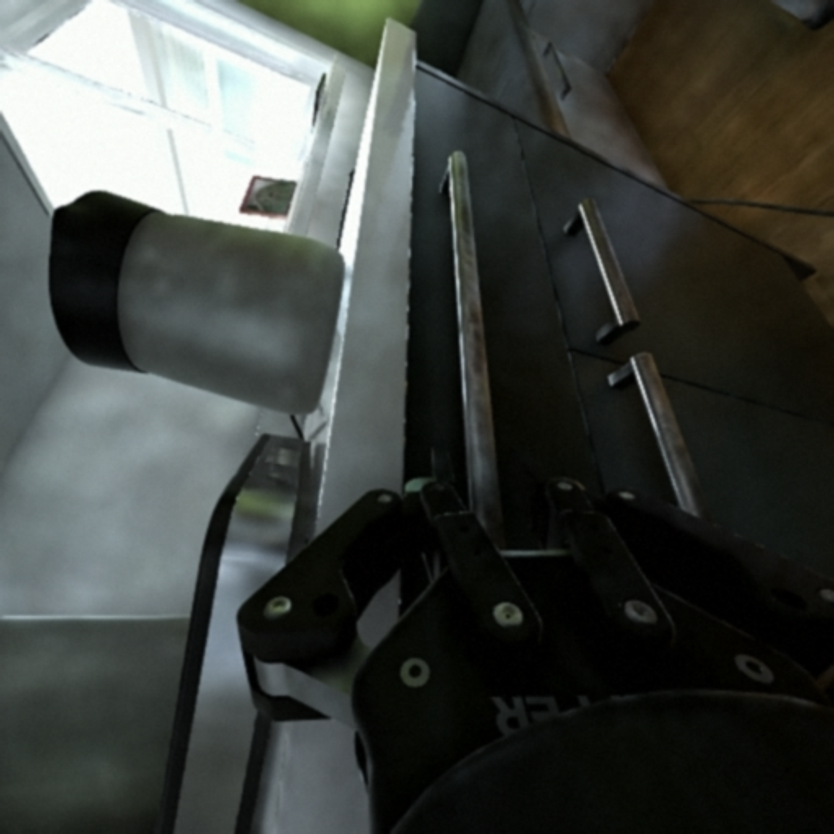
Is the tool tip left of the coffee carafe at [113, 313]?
No.
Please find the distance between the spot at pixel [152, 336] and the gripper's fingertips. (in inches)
~9.3 inches.
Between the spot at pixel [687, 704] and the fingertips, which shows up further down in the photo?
The spot at pixel [687, 704].
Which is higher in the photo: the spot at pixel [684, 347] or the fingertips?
The spot at pixel [684, 347].
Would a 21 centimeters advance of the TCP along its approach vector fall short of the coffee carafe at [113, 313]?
No.
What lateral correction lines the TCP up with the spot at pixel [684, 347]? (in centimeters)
26.1 centimeters to the right.
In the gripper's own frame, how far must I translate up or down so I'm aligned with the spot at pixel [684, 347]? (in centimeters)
3.2 centimeters up.
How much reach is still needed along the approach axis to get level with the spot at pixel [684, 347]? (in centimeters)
~22.1 centimeters.
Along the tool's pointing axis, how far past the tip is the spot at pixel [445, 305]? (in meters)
~0.127 meters.
